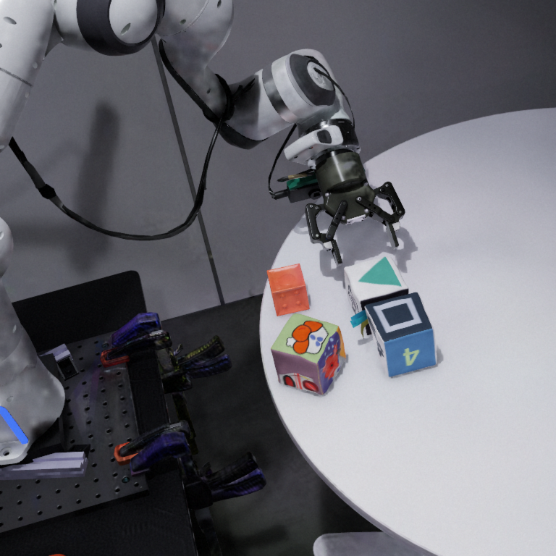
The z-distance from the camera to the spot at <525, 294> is 144 centimetres.
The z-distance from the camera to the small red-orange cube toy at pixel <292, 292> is 146 centimetres.
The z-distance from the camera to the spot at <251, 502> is 211 centimetres.
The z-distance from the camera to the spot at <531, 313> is 141 centimetres.
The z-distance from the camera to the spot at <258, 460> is 219 centimetres.
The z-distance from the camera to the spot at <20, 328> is 120 centimetres.
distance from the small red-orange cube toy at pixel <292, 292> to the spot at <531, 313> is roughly 36 centimetres
